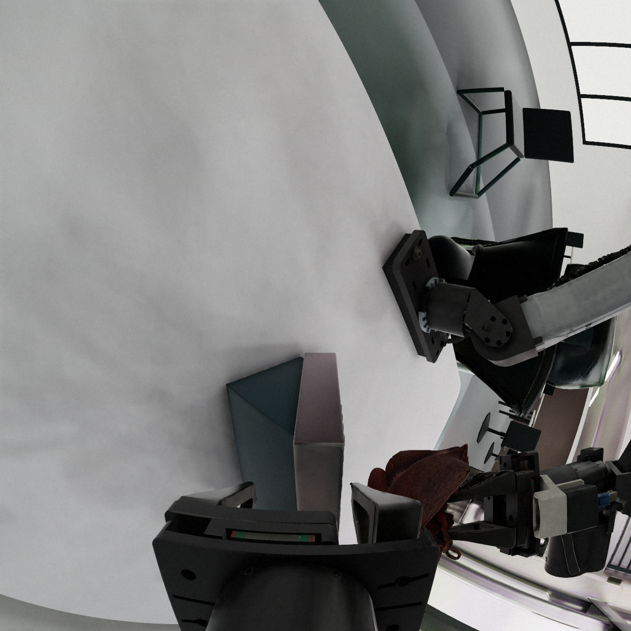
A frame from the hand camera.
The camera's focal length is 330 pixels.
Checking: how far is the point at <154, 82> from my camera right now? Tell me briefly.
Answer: 0.153 m.
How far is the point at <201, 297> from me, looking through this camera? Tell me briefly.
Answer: 0.218 m.
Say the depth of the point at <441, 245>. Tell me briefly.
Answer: 1.119 m, roughly.
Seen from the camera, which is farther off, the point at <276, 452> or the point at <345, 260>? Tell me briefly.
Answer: The point at <345, 260> is the more distant one.
